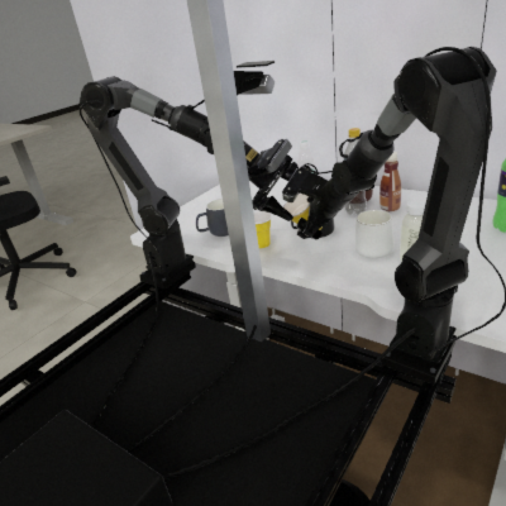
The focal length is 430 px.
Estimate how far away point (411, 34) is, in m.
1.15
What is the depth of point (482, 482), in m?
1.23
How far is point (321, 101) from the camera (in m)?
1.39
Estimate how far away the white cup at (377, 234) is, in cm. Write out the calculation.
Real size ≈ 8.6 cm
Opposite edges: (355, 234), (393, 234)
Apparent size = 393 - 355 = 38 px
Distance = focal length * real size / apparent size = 430 * 8.6 / 38 = 97.3 cm
